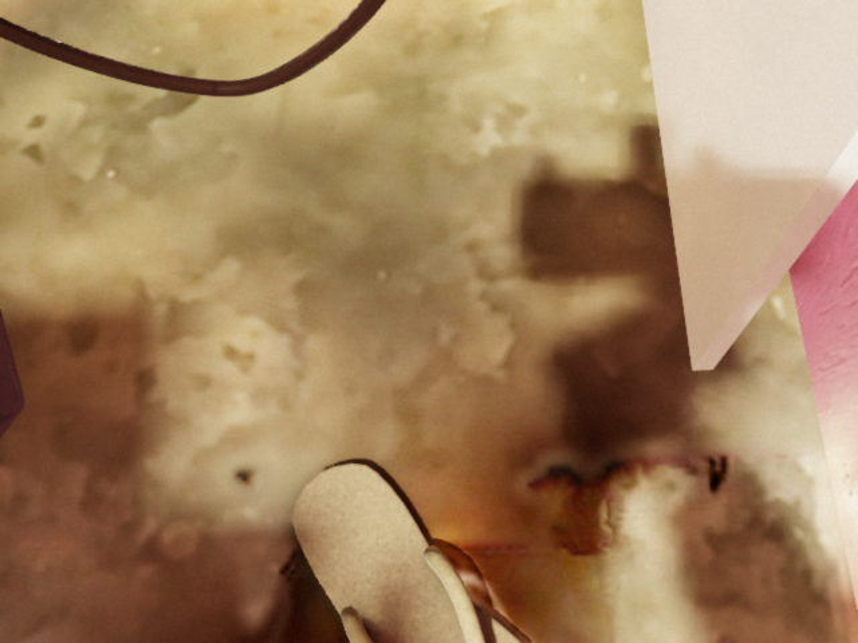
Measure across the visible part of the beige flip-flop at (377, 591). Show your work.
True span ≈ 7.9 cm
Endpoints: (343, 621), (434, 545)
Span in the image = √((434 − 343)² + (621 − 545)²) = 119 px
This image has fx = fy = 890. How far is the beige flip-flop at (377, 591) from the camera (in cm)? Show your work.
Depth = focal length × true span ÷ span in the image = 890 × 7.9 ÷ 119 = 59.1 cm
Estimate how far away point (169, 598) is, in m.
0.630
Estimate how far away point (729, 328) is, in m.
0.591
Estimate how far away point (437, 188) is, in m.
0.742
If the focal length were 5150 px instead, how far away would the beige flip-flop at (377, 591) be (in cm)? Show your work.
Depth = focal length × true span ÷ span in the image = 5150 × 7.9 ÷ 119 = 341.9 cm
